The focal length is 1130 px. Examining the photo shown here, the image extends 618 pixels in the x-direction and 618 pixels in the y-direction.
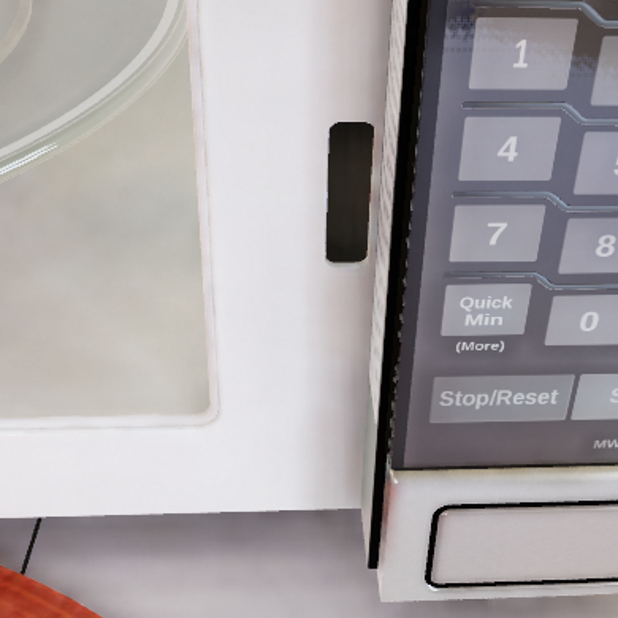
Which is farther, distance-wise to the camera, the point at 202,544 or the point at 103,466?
the point at 202,544

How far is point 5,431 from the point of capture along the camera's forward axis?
10.55 inches

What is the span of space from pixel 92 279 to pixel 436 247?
14.0cm

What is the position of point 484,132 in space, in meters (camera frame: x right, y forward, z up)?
(0.030, 0.194, 0.030)

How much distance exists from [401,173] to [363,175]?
3.2cm

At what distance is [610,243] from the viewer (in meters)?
0.208

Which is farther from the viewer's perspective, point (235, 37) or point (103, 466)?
point (103, 466)

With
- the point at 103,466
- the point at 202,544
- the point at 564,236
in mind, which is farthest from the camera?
the point at 202,544

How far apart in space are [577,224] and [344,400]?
82mm

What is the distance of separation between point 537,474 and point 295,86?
0.096 meters

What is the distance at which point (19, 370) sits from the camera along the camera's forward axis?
287 mm

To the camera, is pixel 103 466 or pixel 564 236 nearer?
pixel 564 236

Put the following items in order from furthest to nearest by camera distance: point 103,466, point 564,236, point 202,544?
point 202,544, point 103,466, point 564,236

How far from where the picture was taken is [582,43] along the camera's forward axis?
18.5cm

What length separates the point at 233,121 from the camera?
223 millimetres

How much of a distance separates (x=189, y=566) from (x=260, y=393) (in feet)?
0.233

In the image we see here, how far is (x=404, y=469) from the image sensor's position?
23.9 centimetres

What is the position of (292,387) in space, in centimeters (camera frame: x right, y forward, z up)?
(-0.4, 26.3, -1.8)

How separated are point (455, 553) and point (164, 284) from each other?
11.7cm

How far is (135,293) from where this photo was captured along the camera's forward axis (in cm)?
31.5

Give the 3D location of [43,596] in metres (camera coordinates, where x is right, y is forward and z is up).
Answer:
(-0.069, 0.293, -0.075)

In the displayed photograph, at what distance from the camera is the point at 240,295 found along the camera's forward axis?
9.72 inches

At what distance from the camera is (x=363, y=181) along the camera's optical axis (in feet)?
0.780
